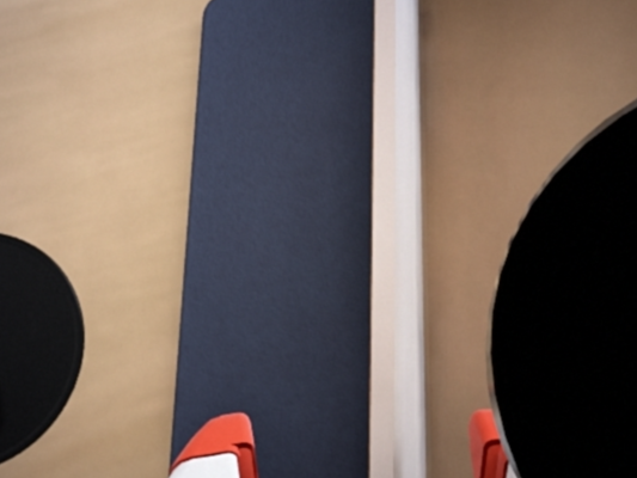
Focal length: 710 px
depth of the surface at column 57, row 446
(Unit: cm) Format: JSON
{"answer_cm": 15.8}
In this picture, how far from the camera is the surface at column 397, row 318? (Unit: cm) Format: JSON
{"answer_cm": 11.0}
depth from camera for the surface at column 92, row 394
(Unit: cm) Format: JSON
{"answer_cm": 16.0}
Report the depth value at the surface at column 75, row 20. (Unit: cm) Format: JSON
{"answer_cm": 18.5}
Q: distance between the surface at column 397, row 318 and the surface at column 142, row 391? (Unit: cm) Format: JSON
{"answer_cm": 7.5}
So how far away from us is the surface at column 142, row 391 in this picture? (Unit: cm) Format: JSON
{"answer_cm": 16.0}
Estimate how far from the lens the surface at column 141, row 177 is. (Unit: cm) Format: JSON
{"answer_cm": 17.3}
